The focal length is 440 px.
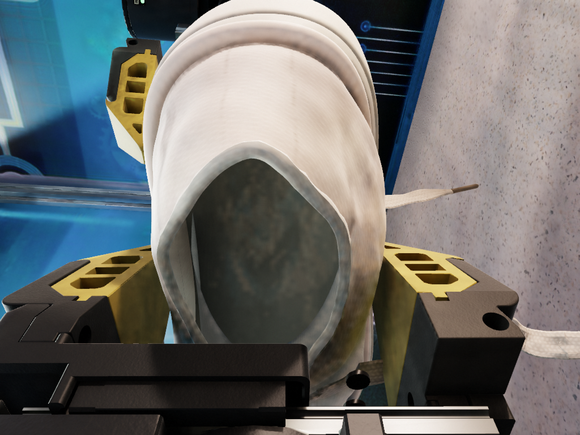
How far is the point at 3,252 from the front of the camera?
2.488ft

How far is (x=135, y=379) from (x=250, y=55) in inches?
3.06

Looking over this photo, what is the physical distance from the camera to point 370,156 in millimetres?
120

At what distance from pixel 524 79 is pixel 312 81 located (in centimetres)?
39.2

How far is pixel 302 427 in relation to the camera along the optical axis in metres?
0.083

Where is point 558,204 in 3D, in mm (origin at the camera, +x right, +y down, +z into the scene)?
(221, -10, 360)

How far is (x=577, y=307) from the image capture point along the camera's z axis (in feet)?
1.088

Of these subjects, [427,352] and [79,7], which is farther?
[79,7]

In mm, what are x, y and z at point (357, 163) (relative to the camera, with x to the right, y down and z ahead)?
(17, -14, 112)

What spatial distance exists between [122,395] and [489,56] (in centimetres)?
52.3

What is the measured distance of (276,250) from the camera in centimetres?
17.3

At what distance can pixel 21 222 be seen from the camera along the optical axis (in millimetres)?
827

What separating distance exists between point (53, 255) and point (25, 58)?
0.343 meters

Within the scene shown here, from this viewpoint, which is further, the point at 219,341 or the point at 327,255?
the point at 327,255

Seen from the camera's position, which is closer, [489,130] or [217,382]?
[217,382]

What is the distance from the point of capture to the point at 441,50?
2.050 ft

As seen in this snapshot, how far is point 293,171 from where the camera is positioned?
0.082 meters
